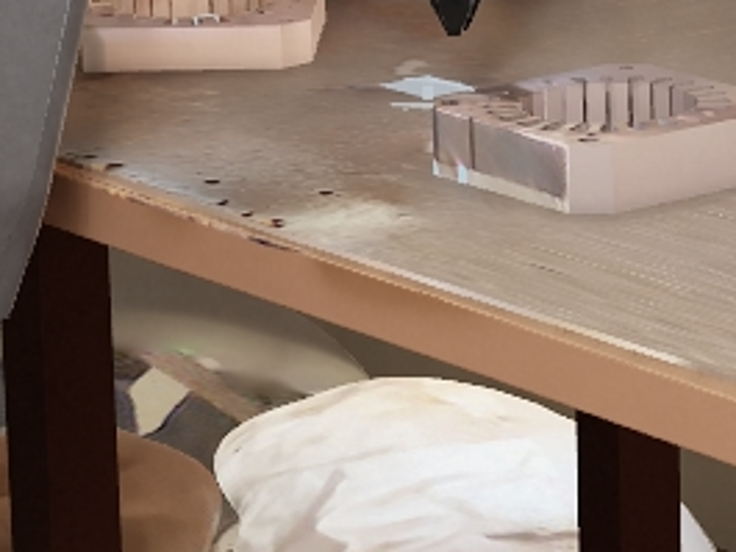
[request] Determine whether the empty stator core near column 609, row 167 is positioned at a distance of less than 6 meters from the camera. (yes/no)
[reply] Yes
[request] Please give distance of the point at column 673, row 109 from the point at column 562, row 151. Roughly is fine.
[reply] Roughly 0.1 meters
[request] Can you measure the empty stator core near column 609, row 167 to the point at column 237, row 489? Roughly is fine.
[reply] Roughly 1.8 meters
